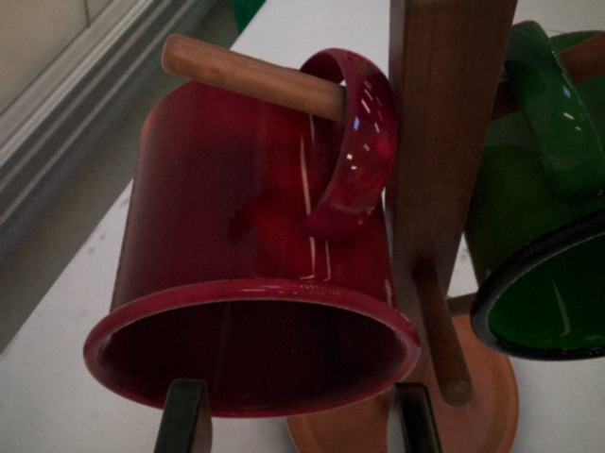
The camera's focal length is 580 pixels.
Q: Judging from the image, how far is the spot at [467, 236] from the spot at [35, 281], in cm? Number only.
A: 69.5
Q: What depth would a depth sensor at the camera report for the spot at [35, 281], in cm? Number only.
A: 75.5
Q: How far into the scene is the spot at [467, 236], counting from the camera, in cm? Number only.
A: 19.1
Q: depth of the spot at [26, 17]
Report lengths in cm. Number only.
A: 61.8
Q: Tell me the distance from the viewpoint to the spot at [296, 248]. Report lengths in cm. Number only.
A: 15.1
